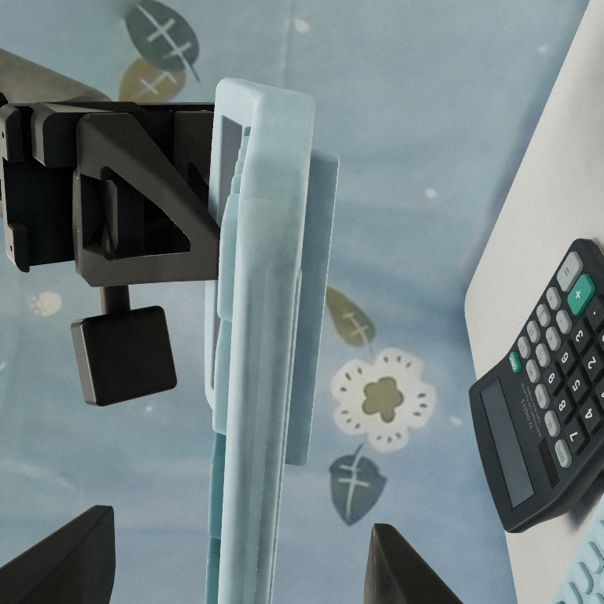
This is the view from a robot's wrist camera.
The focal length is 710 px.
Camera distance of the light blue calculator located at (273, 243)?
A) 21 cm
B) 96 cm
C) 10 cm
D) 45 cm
C

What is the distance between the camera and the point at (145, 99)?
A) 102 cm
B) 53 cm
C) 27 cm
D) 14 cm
B

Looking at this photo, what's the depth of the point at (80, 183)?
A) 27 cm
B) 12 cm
A

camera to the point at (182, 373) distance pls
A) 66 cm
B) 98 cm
A

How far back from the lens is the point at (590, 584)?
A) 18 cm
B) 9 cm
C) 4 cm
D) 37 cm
D

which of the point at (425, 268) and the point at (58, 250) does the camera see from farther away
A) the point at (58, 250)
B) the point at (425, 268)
B

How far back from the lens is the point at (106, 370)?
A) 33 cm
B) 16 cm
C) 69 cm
A

